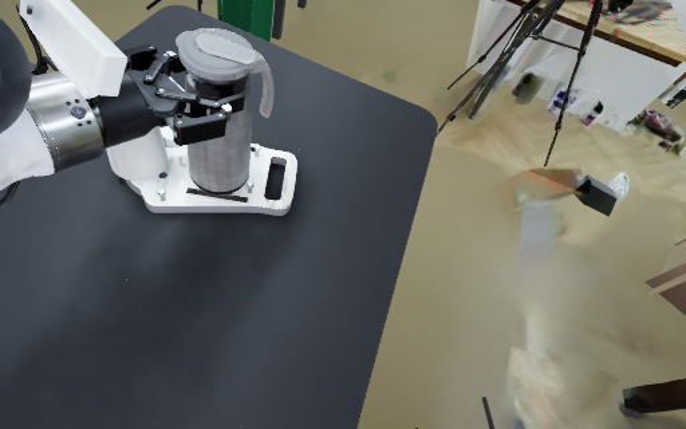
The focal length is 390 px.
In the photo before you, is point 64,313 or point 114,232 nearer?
point 64,313

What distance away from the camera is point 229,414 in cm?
49.3

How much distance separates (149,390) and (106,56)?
386 mm

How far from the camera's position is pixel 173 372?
504 mm

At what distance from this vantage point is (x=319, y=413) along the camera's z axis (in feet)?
1.70

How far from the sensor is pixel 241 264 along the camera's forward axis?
60.5cm

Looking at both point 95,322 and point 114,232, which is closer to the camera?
point 95,322

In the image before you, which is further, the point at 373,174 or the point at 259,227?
the point at 373,174

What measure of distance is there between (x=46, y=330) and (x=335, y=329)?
373 millimetres

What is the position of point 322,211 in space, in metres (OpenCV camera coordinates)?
(-0.037, -0.006, 0.695)

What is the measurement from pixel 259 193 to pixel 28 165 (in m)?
0.34

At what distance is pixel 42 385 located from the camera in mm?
464

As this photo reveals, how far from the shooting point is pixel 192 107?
450mm

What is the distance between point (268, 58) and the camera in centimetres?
88.6

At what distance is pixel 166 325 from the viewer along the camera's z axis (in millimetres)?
532

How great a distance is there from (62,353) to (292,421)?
297 millimetres

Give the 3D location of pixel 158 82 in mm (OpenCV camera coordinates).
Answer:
(-210, -151, 451)
